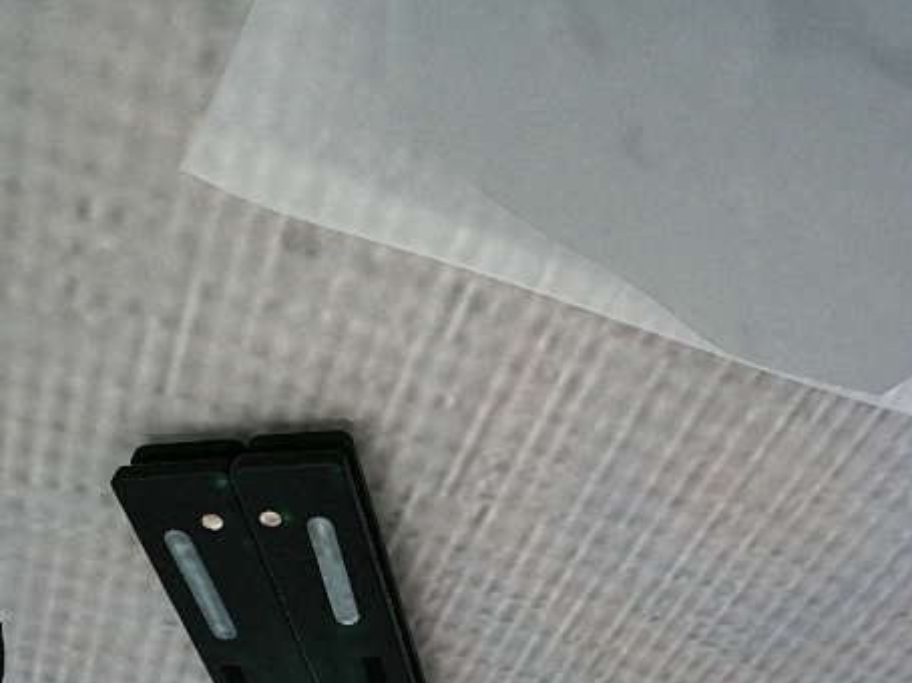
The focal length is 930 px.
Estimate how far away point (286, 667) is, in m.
0.285
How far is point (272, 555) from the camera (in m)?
0.255
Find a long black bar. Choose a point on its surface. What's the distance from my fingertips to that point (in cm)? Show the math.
Where the fingertips would meet: at (497, 552), depth ≈ 8.5 cm
Long black bar: at (248, 605), depth ≈ 26.8 cm
Ahead = object depth − fingertip depth = 26.8 − 8.5 = 18.3 cm
Right of the fingertips ≈ -7.5 cm
Down from the fingertips ≈ 5.5 cm
Distance = √(ahead² + right² + down²) = √(18.3² + (-7.5)² + 5.5²) = 20.5 cm
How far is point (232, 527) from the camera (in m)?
0.249
